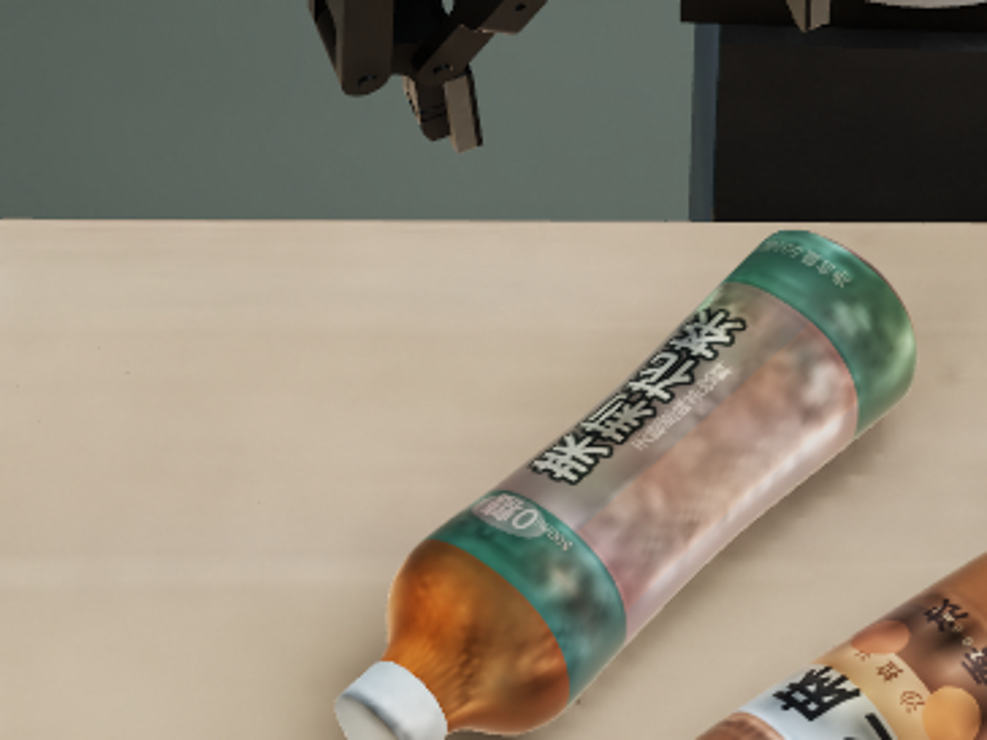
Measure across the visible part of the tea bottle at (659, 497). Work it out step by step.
Actual size ≈ 5.8 cm
Opposite edges: (583, 414), (712, 555)
Size in pixels = √((712 - 583)² + (555 - 414)²) = 191 px
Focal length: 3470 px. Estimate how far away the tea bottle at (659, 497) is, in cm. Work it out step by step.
Depth = focal length × actual size / size in pixels = 3470 × 5.8 / 191 = 105.4 cm
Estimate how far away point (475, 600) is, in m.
0.991
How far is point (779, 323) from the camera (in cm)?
106.0
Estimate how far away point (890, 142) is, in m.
1.269
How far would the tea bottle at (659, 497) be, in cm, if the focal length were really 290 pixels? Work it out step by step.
Depth = focal length × actual size / size in pixels = 290 × 5.8 / 191 = 8.8 cm
